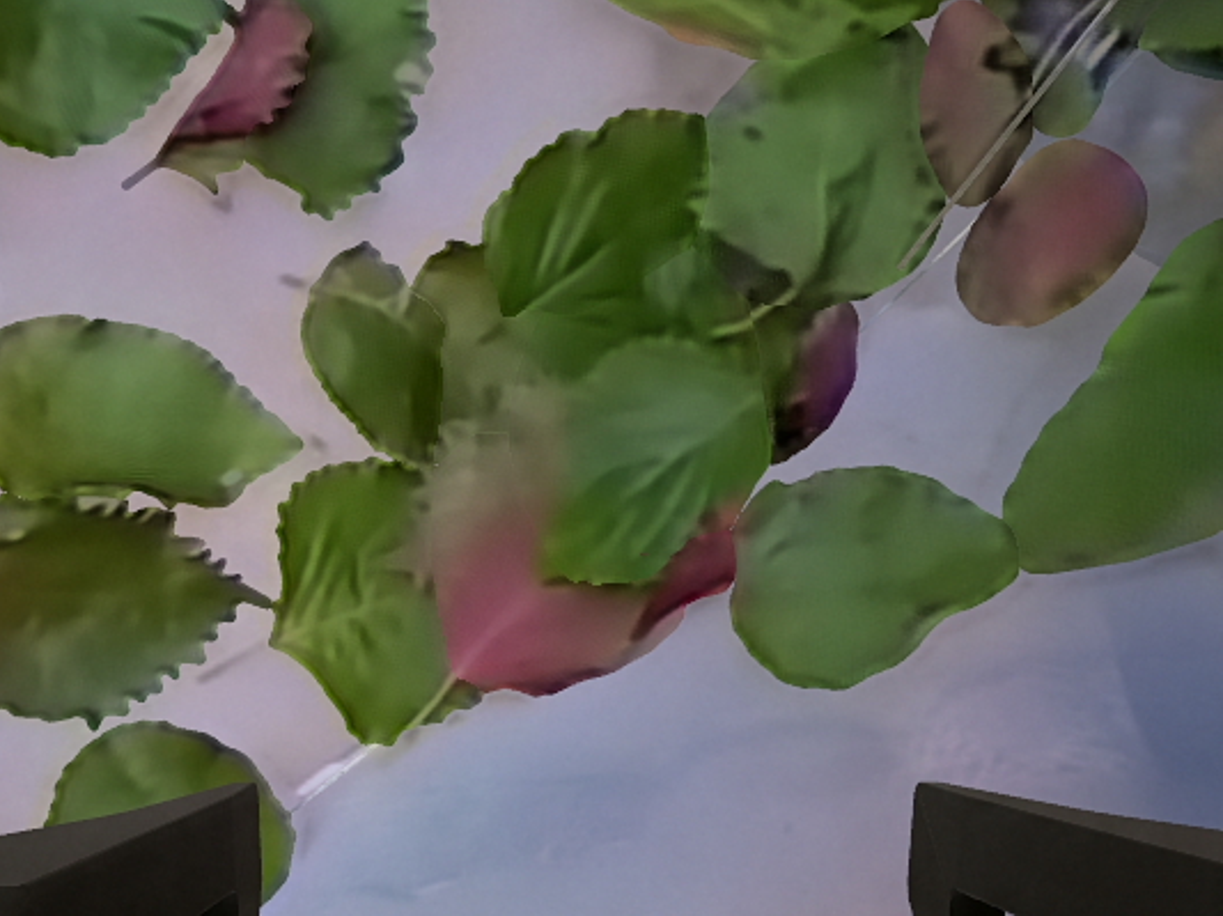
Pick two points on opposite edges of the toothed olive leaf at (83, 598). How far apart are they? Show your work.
Physical size ≈ 6.2 cm
Endpoints: (13, 493), (147, 695)
Size in the image = √((147 - 13)² + (695 - 493)²) = 242 px
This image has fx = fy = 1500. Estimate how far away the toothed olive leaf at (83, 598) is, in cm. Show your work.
Depth = focal length × physical size / size in the image = 1500 × 6.2 / 242 = 38.4 cm
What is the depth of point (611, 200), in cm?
39.9
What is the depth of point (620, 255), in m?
0.40
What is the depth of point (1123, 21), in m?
0.37
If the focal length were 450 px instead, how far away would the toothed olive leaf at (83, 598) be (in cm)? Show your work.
Depth = focal length × physical size / size in the image = 450 × 6.2 / 242 = 11.5 cm
